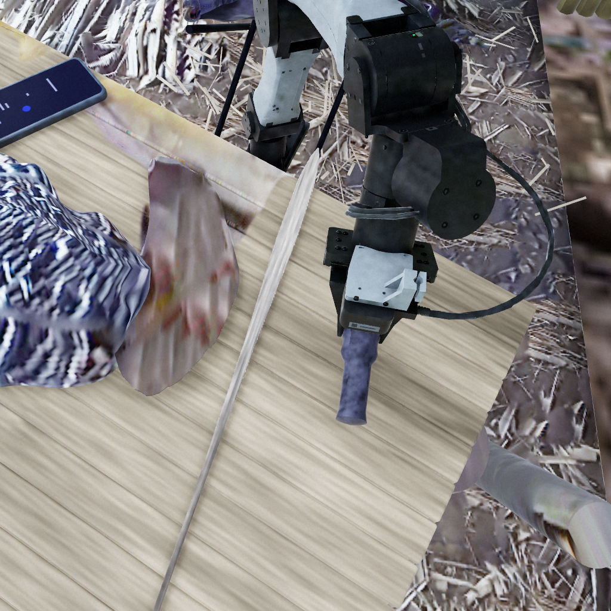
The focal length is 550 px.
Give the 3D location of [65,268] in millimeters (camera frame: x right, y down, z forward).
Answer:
(-216, -33, 499)

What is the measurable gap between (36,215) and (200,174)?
0.738ft

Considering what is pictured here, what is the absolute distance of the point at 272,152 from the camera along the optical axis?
0.939m

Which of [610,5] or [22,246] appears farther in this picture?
[610,5]

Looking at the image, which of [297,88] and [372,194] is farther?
[297,88]

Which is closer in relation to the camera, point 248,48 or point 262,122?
point 262,122

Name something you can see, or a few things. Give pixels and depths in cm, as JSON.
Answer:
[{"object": "folding stool", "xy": [243, 6], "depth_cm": 116.3}, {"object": "smartphone", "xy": [77, 93], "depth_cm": 70.3}, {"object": "flat brown slab", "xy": [184, 201], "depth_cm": 64.7}, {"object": "long wooden stick", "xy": [281, 244], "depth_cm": 63.5}]

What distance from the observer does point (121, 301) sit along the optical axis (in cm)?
54.8

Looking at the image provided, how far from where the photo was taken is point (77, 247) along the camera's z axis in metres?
0.510

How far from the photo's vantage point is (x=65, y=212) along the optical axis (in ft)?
1.789

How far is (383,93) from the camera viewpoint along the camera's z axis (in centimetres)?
41.3

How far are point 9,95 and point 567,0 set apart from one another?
1.724 metres

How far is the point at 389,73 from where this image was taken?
1.336 ft

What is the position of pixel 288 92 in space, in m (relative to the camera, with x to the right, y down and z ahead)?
(-0.023, -0.289, 0.753)

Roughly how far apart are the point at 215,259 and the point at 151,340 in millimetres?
118

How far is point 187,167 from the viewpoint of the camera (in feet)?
2.214

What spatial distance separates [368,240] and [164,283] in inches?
9.18

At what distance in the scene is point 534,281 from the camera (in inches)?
18.66
